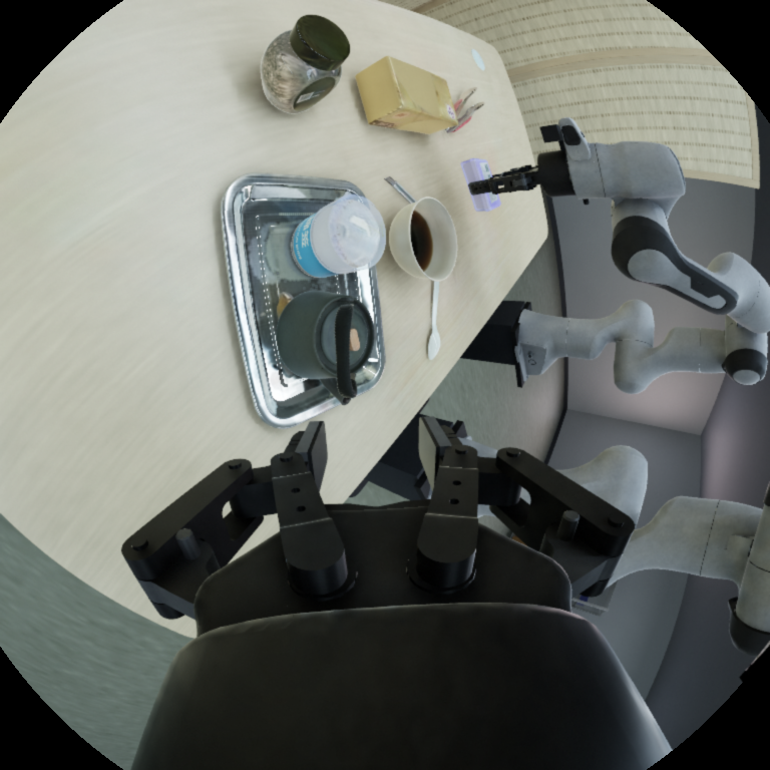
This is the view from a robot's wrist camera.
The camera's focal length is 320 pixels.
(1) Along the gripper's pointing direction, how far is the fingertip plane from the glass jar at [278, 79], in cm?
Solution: 12.7
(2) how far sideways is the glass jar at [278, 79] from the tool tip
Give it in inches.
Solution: 3.5 left
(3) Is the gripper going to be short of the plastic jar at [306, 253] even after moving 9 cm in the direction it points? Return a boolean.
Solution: true
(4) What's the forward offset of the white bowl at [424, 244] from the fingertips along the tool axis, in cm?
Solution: 33.5
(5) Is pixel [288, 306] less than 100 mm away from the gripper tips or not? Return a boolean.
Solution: false
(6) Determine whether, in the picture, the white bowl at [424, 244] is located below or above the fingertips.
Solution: above
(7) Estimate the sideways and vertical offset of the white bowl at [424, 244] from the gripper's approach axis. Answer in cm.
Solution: 8.4 right, 15.6 up
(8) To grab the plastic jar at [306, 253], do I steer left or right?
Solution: left
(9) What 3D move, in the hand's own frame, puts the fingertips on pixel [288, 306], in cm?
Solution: 8.2 left, 6.5 up, 18.3 forward
